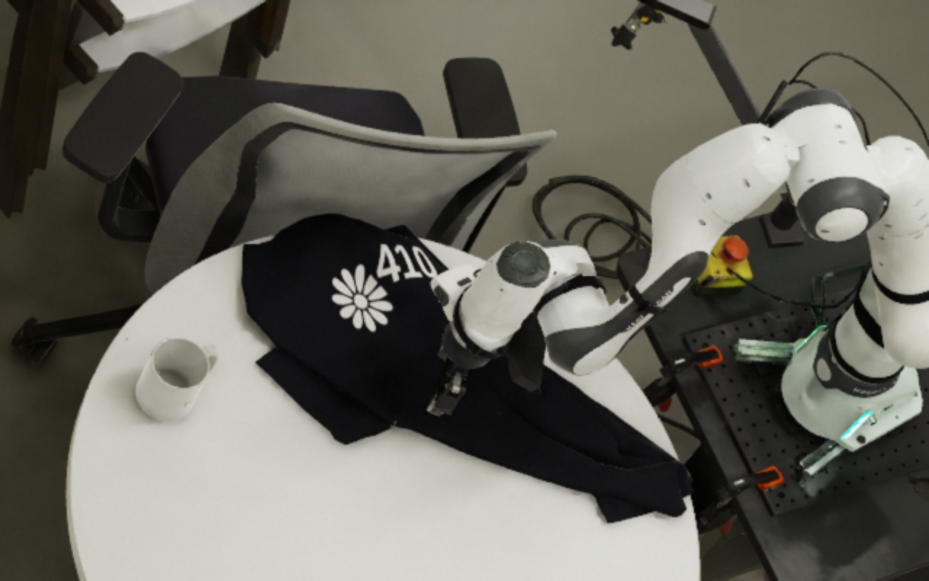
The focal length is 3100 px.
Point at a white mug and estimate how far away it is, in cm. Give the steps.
Position in the image: (166, 378)
Edge pixels: (154, 418), (192, 341)
Size in pixels = sqrt((192 - 154)**2 + (418 - 341)**2) = 86 px
Physical size ~ 12.0 cm
Depth = focal length * physical size / size in pixels = 3100 * 12.0 / 86 = 432.6 cm
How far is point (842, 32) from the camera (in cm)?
602.3
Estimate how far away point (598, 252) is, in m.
5.573
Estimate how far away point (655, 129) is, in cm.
575.4
